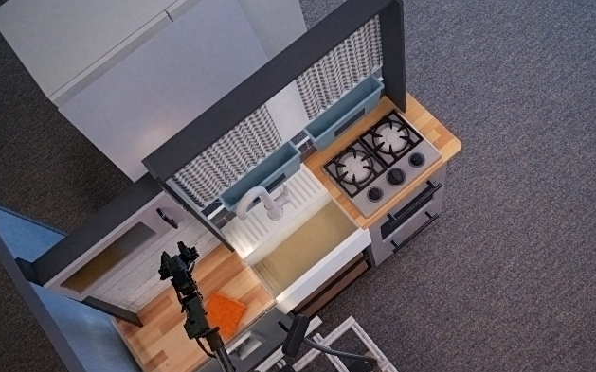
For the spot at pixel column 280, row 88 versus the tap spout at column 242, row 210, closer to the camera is the spot at pixel column 280, row 88.
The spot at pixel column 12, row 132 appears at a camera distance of 8.9 ft.
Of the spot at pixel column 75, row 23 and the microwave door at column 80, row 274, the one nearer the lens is the microwave door at column 80, row 274.
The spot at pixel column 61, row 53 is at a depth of 6.2 ft.
